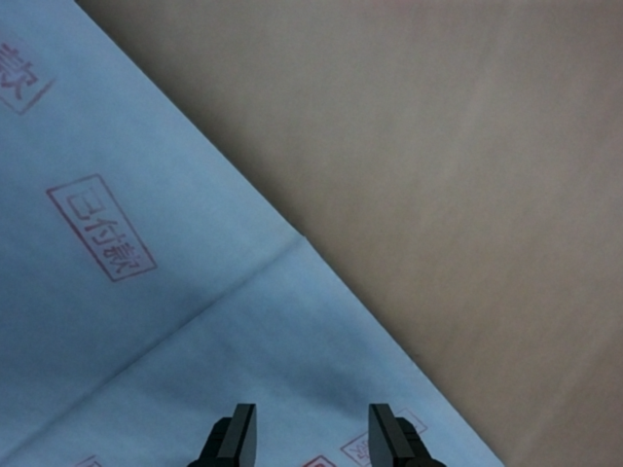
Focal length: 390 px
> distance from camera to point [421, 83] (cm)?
approx. 12.2 cm
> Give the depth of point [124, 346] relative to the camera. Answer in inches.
approx. 5.8 in
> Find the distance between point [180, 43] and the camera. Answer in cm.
approx. 11.5 cm
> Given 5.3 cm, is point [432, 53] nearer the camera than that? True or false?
false
